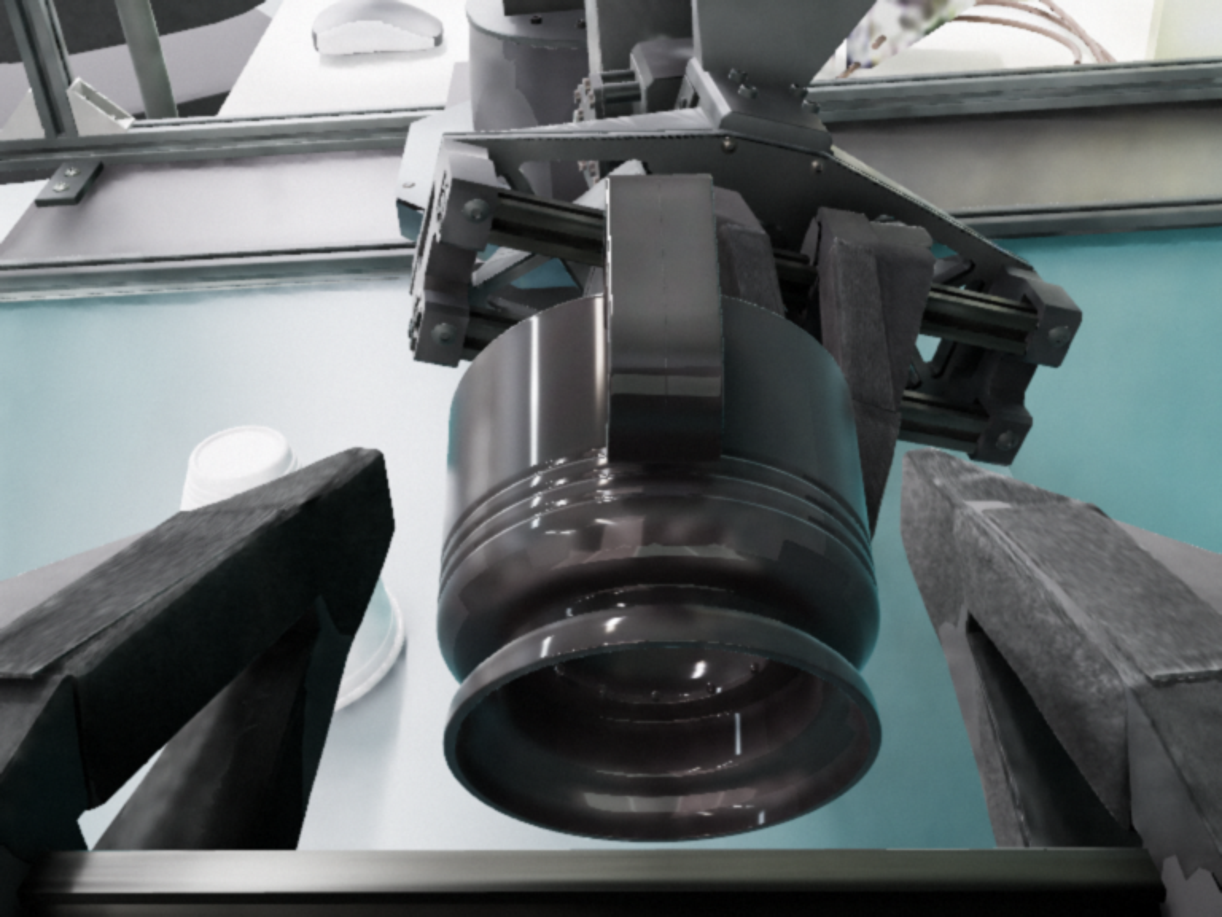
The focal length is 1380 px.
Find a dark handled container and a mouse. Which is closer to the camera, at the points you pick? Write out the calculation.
Dark handled container: pixel (643, 473), depth ≈ 20.6 cm
Mouse: pixel (336, 26), depth ≈ 99.3 cm
Depths: 20.6 < 99.3
Closer: dark handled container
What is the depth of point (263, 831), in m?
0.127
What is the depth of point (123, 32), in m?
1.575
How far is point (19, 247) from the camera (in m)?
0.743
